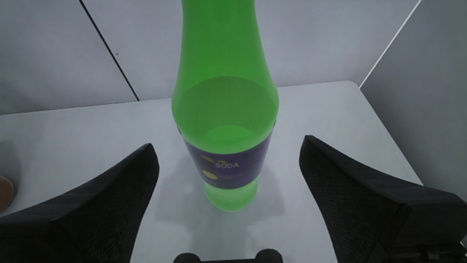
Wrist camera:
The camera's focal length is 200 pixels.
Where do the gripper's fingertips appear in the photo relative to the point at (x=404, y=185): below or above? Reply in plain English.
The gripper's fingertips appear above the point at (x=404, y=185) in the photo.
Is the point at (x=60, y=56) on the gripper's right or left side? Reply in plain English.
For the point at (x=60, y=56), it's left.
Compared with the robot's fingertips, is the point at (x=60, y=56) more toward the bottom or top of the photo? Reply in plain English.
The point at (x=60, y=56) is nearer the top of the photo than the robot's fingertips.
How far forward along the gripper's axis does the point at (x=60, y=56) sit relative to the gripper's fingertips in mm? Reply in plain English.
Around 179 millimeters to go.
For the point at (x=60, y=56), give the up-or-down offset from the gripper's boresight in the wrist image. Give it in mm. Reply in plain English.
Just 30 millimeters up.
